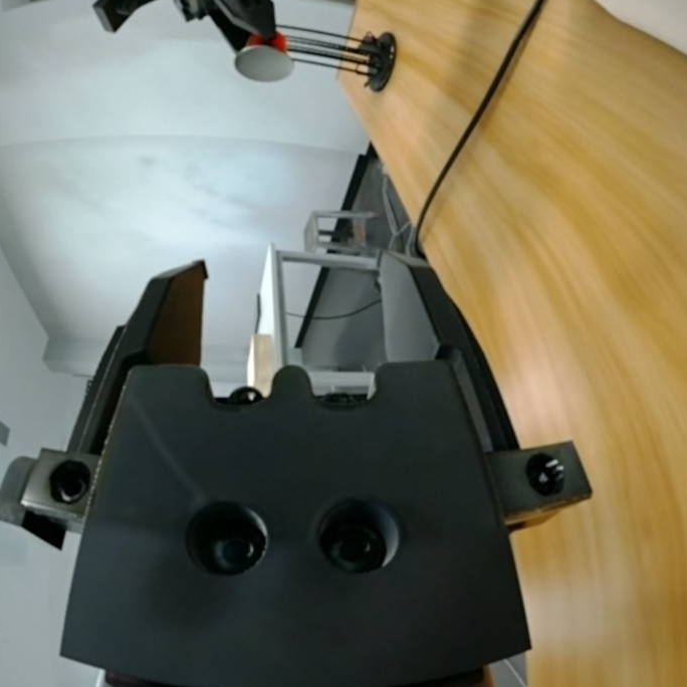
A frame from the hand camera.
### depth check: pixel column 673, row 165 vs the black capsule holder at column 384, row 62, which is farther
black capsule holder at column 384, row 62

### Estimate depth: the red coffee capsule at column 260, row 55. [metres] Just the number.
0.166

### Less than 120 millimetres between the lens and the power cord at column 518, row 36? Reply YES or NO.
NO.

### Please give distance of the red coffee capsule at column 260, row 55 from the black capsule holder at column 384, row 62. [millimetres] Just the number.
417

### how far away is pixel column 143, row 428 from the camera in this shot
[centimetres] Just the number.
3.1

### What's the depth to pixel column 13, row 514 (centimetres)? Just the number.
3.0

